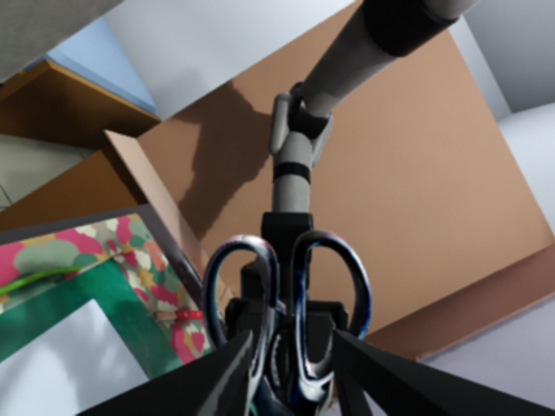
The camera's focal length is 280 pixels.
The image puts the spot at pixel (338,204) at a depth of 64.2 cm.
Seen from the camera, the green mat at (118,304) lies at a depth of 33.9 cm.
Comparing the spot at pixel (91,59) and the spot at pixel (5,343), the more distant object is the spot at pixel (91,59).
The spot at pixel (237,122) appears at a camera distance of 63.0 cm.
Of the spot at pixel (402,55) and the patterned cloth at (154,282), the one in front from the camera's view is the spot at pixel (402,55).
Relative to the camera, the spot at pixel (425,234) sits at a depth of 64.1 cm.
